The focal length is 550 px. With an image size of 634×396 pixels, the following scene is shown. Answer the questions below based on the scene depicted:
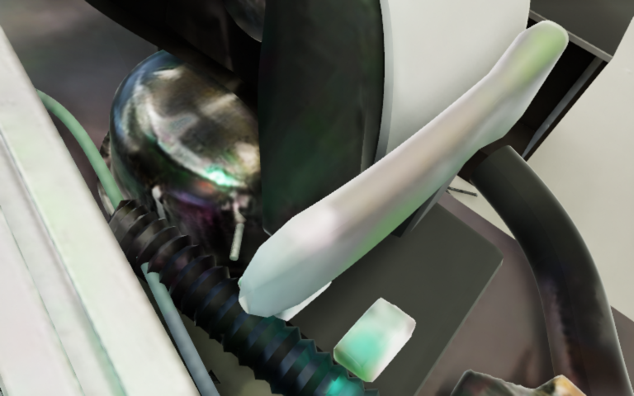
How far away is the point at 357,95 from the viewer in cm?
11.4

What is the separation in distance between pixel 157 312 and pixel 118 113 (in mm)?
76

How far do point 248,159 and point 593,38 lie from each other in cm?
98.3

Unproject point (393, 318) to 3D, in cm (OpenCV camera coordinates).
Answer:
(1.6, 2.5, 11.4)

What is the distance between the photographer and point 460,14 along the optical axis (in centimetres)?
12.9

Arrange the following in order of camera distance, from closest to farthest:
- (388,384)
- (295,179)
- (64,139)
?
(295,179) < (388,384) < (64,139)

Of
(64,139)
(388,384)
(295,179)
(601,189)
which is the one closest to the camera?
(295,179)

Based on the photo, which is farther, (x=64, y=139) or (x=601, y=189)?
(x=601, y=189)

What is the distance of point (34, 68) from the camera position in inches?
10.22

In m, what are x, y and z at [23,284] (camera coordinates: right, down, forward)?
(-0.077, 0.023, 0.145)

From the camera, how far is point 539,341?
237 millimetres

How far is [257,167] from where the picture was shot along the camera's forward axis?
19.9 cm

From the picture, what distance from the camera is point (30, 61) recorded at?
0.26 meters

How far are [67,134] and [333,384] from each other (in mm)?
158

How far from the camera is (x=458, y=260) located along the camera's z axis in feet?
0.78

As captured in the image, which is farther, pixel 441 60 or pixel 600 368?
pixel 600 368

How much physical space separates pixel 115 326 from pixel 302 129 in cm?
7.6

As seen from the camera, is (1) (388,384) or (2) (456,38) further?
(1) (388,384)

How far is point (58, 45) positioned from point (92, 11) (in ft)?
0.11

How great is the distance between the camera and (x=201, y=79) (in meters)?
0.21

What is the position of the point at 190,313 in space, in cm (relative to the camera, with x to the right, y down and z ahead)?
(-4.4, 4.1, 19.3)

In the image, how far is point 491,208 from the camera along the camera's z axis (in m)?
1.27

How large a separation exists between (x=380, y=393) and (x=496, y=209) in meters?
0.11
